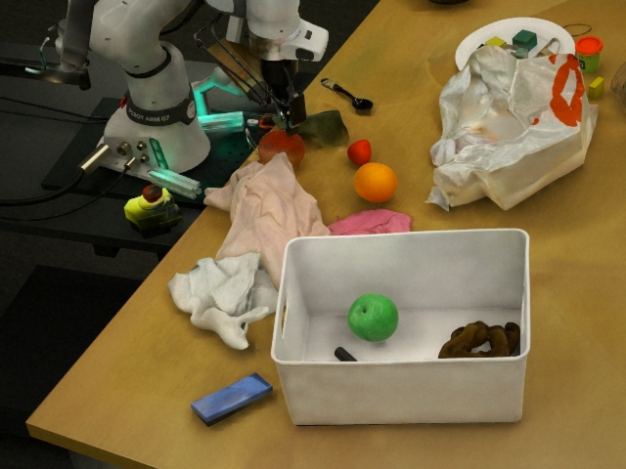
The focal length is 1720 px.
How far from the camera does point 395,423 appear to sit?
2588 mm

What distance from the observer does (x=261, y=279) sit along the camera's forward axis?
2.851m

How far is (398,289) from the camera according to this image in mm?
2751

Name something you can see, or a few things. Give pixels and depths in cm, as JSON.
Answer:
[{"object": "light gray cloth", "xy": [222, 302], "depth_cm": 279.4}, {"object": "blue rectangular block", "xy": [210, 412], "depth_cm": 262.9}, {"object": "pale pink cloth", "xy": [269, 223], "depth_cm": 287.2}, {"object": "white plastic bag", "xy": [526, 138], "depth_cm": 287.3}, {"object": "orange fruit", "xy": [380, 178], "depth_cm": 294.3}]

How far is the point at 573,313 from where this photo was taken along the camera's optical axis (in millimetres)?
2726

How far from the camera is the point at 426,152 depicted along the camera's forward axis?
3.086 meters

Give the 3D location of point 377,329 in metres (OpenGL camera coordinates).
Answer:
(0.100, -0.148, -2.676)

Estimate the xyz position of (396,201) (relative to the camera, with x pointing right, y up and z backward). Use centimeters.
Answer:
(14.6, 5.7, -299.4)

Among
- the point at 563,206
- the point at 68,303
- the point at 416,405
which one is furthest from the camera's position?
the point at 68,303

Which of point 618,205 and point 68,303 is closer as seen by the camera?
point 618,205

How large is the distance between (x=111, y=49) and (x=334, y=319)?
63.5 cm

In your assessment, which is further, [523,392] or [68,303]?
[68,303]

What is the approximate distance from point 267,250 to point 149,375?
29.0 cm

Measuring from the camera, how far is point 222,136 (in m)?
3.323

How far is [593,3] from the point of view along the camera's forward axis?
337.5 centimetres

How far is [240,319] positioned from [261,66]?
0.430m

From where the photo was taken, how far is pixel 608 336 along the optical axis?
2.676 meters

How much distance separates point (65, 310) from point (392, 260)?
1400mm
